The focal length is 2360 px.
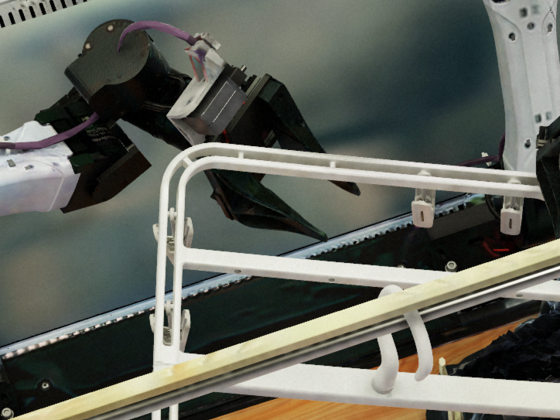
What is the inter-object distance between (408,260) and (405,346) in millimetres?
89

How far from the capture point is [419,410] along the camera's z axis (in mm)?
2196

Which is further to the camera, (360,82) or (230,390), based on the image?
(360,82)

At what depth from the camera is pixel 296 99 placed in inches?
93.09

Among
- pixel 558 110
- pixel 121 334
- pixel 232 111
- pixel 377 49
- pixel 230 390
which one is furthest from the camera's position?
pixel 377 49

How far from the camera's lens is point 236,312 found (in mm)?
2248

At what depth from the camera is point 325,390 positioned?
1692 millimetres

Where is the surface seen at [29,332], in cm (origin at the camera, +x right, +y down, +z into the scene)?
(-23.8, 11.7, 225.2)

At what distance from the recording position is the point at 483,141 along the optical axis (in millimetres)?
2332

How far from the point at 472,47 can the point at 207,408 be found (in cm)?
47.2

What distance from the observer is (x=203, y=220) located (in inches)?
90.64

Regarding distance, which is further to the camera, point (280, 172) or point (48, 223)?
point (48, 223)

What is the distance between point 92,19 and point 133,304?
0.330m

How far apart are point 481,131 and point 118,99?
0.550 meters

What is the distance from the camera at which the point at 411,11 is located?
2409mm

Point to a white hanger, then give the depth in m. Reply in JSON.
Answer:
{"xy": [222, 261], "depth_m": 1.726}

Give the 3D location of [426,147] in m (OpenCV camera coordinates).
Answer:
(0.145, -0.062, 2.331)

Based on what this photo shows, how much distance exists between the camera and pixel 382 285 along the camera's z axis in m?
1.749
